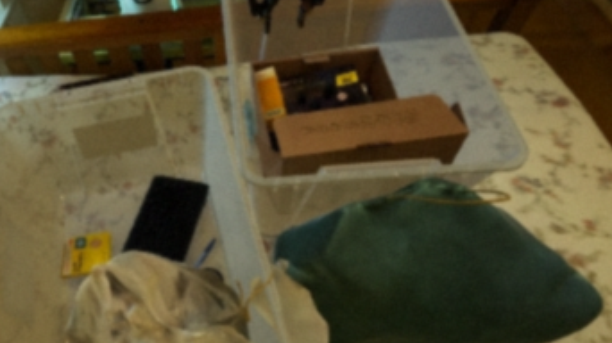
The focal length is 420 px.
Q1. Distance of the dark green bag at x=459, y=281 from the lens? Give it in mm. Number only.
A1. 524

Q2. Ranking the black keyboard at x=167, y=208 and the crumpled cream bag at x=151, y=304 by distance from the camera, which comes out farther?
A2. black keyboard

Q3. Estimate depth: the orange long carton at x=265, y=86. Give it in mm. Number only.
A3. 916

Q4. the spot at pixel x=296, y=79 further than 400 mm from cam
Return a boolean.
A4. true

